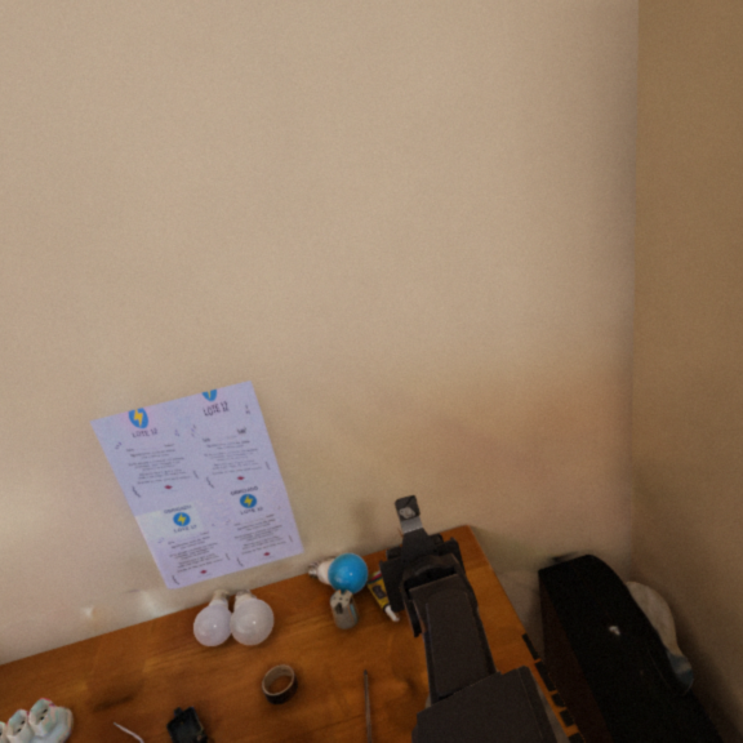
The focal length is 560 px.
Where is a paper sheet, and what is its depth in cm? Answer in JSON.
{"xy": [232, 489], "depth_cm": 79.6}
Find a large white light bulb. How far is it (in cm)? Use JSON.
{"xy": [254, 610], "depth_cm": 76.6}
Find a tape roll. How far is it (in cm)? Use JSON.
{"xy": [284, 697], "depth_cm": 69.5}
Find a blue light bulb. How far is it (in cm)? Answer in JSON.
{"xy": [346, 573], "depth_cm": 80.6}
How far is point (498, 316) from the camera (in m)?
0.781
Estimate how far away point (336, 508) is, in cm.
85.1
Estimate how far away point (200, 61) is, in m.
0.583
